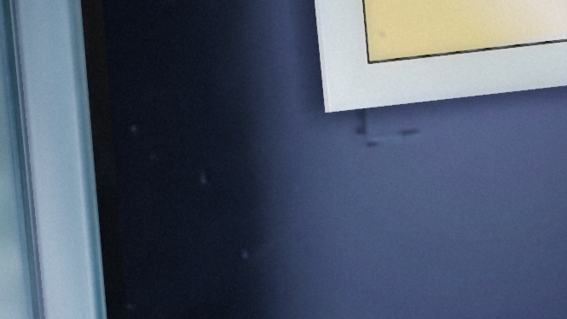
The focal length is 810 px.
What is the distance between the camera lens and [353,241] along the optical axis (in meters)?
0.39

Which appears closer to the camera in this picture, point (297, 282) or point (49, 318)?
point (49, 318)

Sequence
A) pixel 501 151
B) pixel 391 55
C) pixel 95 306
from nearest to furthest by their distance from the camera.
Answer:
pixel 95 306, pixel 391 55, pixel 501 151

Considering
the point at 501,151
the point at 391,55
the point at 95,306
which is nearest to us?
the point at 95,306

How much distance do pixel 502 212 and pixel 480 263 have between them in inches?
1.07

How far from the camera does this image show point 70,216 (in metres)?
0.30

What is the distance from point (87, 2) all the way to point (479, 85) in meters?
0.17

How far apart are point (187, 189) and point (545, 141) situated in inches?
6.66

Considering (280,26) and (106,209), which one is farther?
(280,26)

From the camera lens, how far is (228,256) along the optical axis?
0.39 meters

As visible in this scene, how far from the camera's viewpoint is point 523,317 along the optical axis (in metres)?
0.40

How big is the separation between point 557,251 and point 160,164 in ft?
0.64

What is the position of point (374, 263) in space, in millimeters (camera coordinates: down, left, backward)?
(50, -44, -393)

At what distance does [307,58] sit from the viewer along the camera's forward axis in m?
0.37

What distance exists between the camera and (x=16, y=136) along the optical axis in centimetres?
30.6

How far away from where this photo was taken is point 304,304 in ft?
1.30

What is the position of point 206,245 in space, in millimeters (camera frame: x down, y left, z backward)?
(41, 37, -389)

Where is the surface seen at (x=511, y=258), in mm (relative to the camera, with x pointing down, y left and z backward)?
(47, -109, -394)

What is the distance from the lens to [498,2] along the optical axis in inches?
13.88

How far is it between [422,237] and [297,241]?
59mm

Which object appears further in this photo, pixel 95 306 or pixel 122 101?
pixel 122 101

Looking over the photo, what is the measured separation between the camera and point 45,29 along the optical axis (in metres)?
0.29

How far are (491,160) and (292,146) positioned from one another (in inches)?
3.70
